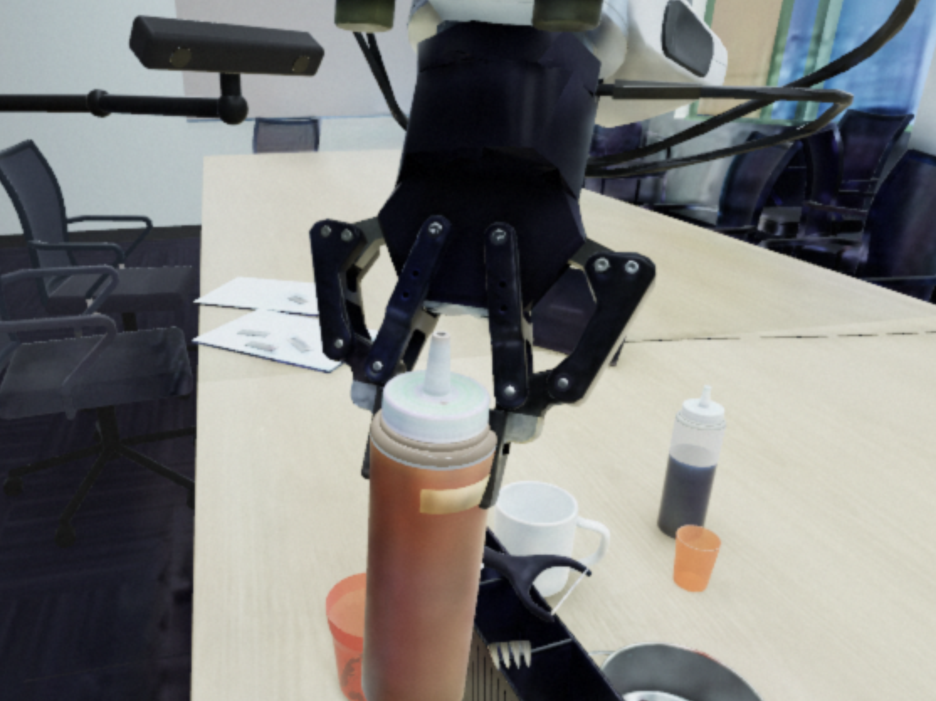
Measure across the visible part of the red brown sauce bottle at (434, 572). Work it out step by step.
Actual size ≈ 4.5 cm
Endpoints: (366, 564), (479, 578)
Apparent size = √((479 − 366)² + (578 − 564)²) = 114 px
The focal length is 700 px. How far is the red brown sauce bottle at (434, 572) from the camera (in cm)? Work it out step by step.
Depth = focal length × actual size ÷ apparent size = 700 × 4.5 ÷ 114 = 27.6 cm
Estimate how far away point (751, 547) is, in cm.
74.8
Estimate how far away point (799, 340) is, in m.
1.309
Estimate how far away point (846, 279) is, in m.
1.673
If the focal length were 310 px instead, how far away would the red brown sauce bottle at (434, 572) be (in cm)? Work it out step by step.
Depth = focal length × actual size ÷ apparent size = 310 × 4.5 ÷ 114 = 12.2 cm
